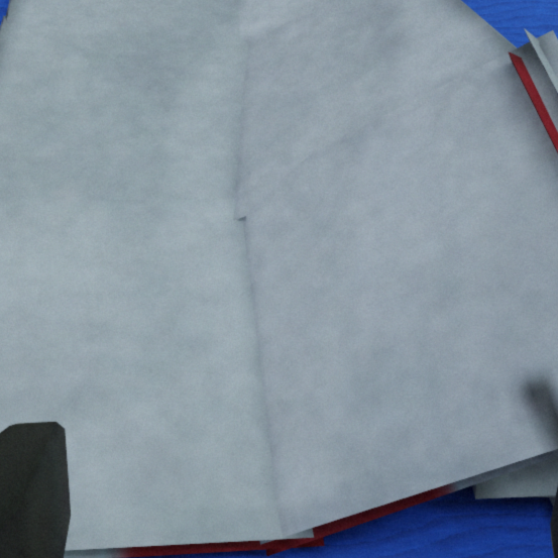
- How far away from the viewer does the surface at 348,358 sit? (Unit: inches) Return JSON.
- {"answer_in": 6.8}
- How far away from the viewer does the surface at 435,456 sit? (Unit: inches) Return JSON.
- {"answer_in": 6.0}
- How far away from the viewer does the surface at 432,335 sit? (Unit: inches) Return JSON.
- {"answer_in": 6.5}
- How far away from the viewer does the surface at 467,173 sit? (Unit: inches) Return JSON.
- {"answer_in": 7.1}
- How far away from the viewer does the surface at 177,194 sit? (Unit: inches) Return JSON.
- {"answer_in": 8.4}
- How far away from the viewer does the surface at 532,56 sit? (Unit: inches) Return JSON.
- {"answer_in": 7.3}
